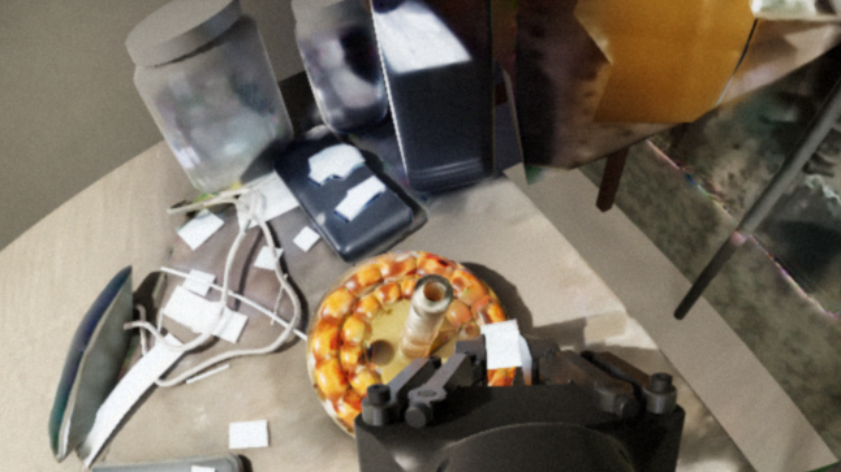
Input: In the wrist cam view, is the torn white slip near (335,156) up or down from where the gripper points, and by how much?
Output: 11.2 centimetres up.
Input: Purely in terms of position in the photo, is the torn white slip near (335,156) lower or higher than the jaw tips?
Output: Higher.
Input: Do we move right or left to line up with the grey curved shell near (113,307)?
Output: Left.
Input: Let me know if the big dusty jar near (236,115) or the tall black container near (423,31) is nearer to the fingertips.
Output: The tall black container.
